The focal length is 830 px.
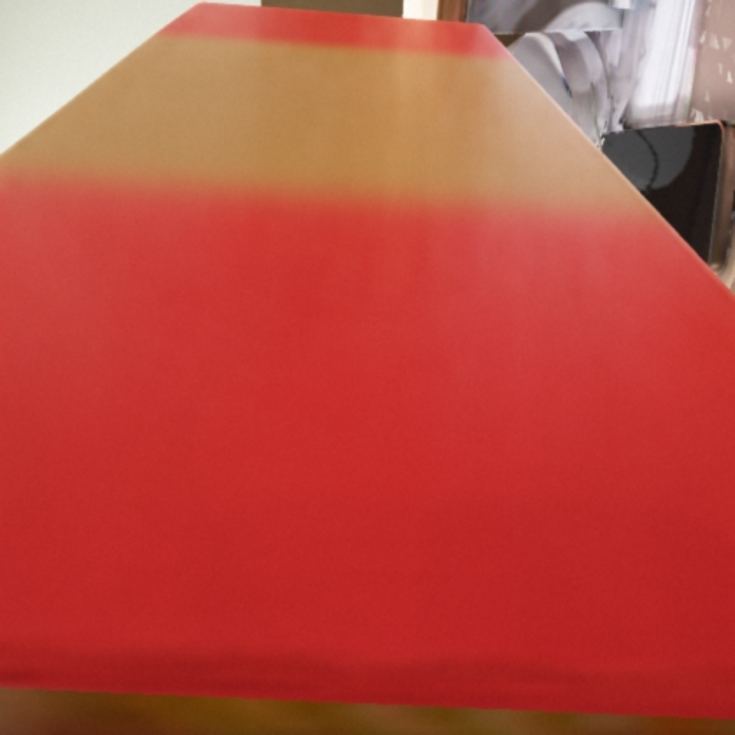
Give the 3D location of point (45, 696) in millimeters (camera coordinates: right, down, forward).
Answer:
(-12, 12, 31)

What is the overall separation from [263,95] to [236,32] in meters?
0.05

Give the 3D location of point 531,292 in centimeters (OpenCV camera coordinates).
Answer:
(1.2, -0.6, 6.2)

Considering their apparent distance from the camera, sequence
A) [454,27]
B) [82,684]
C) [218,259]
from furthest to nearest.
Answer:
1. [454,27]
2. [218,259]
3. [82,684]

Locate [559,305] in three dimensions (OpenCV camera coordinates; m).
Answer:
(0.014, -0.005, 0.060)

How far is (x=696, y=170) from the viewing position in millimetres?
455

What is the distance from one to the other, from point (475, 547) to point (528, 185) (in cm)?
5.6

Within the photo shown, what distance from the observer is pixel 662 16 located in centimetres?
50.8

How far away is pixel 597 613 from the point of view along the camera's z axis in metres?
0.03

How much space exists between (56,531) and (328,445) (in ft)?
0.04

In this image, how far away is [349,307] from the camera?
58 mm

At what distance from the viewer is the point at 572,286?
0.06m

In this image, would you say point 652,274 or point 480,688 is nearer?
point 480,688

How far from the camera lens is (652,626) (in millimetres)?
34

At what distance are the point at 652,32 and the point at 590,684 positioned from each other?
0.56m

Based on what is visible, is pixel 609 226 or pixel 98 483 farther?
pixel 609 226

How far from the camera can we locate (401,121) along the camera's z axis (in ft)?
0.34

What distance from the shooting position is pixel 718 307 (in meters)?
0.06

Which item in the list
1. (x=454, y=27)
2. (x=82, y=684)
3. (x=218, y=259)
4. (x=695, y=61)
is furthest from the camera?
(x=695, y=61)

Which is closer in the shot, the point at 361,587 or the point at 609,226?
the point at 361,587

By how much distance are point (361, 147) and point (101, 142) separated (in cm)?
2.8

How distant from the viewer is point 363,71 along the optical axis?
5.13 inches
